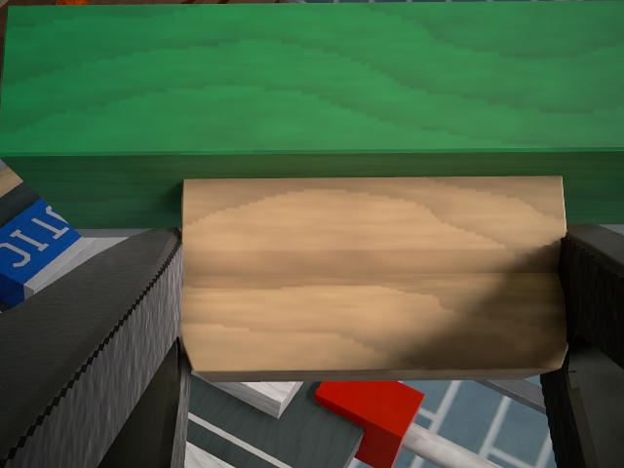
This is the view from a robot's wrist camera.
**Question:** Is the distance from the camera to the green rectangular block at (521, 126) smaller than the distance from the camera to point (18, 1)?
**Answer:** Yes

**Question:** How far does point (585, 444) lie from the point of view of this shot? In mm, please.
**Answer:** That's 82 millimetres.

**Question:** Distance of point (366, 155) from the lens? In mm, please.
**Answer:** I'd say 82 millimetres.

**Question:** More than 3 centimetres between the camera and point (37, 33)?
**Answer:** Yes

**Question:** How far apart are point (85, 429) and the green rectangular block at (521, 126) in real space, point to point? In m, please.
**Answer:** Estimated: 0.051 metres.

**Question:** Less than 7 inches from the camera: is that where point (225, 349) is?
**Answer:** Yes

